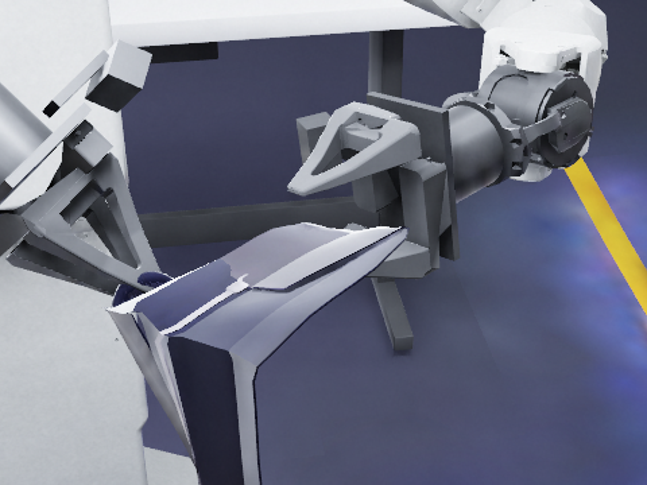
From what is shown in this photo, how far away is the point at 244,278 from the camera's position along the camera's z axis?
653 millimetres

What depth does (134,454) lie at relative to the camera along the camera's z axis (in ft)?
4.344

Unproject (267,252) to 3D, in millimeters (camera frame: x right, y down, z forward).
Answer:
(-32, 6, 672)

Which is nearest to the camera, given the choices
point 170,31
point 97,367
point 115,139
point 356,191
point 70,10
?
point 356,191

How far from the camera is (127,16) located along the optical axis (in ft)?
7.060

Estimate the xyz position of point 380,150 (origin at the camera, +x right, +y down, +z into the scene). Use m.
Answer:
(0.034, -0.054, 0.689)

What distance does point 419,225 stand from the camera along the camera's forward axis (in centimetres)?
73.2

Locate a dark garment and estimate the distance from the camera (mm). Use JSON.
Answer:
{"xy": [312, 263], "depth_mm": 636}

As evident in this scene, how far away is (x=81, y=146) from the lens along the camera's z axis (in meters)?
0.642

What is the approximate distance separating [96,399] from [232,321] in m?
0.699

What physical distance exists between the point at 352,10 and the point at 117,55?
1.530 metres

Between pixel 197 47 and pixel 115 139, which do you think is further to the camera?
pixel 197 47

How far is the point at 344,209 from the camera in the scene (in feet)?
8.803

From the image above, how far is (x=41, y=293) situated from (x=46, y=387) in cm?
12.1

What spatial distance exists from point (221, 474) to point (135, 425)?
0.692 meters

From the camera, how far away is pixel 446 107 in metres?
0.809

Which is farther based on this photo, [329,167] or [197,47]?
[197,47]

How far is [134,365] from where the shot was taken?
125.6cm
